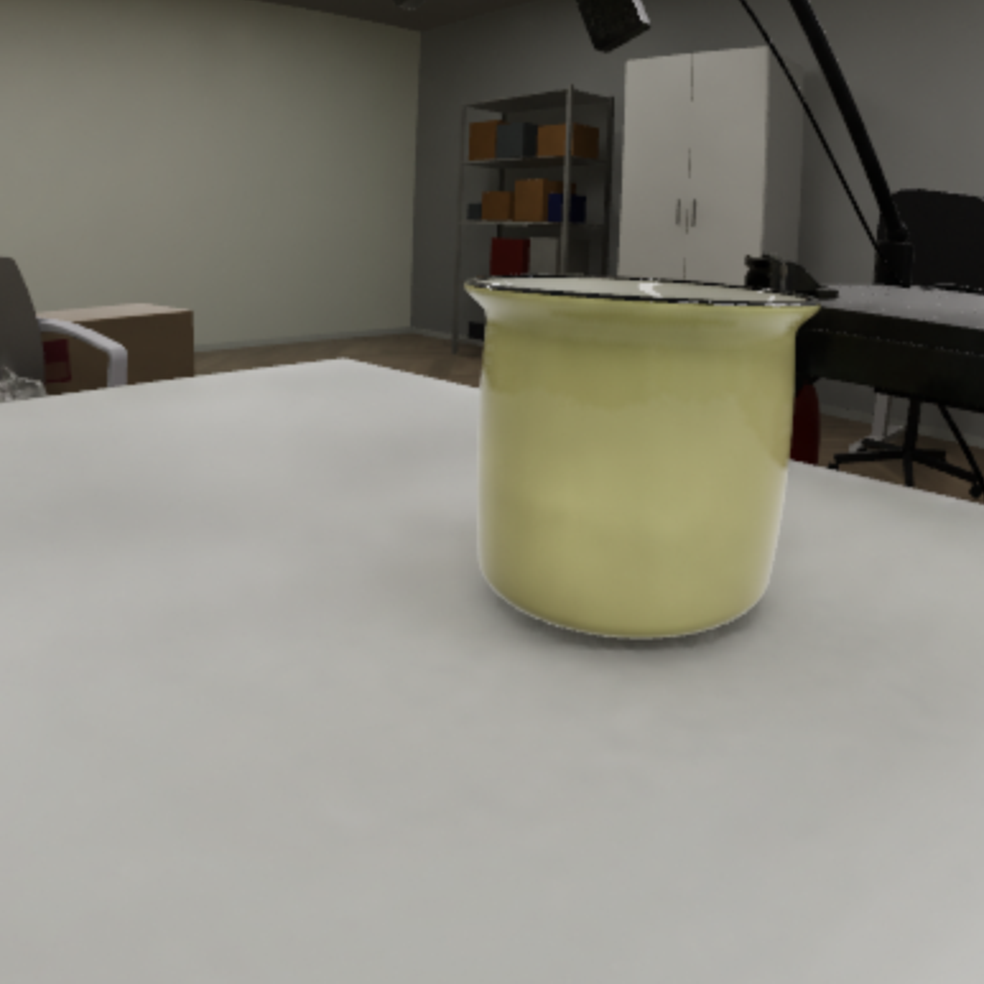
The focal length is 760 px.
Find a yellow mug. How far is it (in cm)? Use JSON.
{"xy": [653, 539], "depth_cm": 17.1}
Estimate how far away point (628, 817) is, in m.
0.122
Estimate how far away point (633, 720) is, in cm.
15.2
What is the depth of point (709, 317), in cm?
15.8
